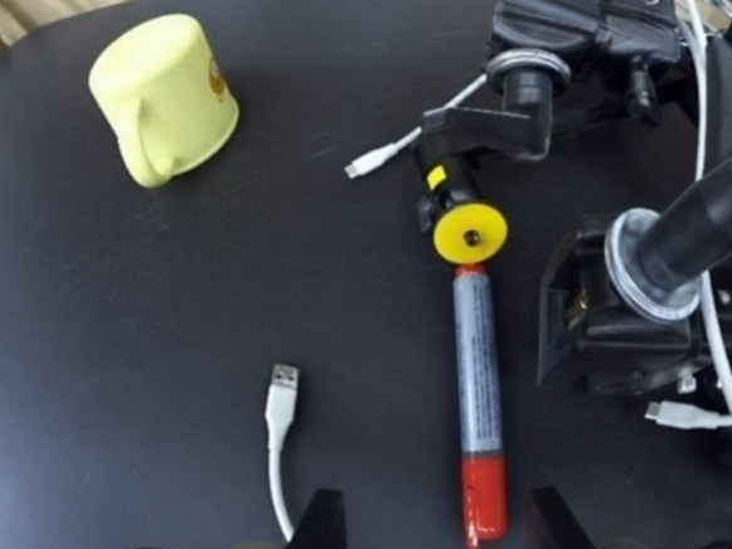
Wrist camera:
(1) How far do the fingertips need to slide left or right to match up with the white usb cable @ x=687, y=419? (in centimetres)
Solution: 11.1 centimetres to the right
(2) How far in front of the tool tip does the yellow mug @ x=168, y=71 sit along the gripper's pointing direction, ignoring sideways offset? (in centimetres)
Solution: 8.8 centimetres
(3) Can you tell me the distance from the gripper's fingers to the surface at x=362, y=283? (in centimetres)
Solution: 13.7 centimetres
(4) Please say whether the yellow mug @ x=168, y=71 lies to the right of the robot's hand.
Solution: no
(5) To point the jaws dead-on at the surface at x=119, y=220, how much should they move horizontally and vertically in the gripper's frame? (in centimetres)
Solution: 21.7 centimetres to the left, 10.6 centimetres up
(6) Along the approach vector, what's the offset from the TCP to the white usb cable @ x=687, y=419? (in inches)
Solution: 1.9 inches
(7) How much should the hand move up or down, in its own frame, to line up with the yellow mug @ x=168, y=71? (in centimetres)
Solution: 18.9 centimetres up
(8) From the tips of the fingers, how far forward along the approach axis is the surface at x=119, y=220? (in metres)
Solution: 0.134 metres
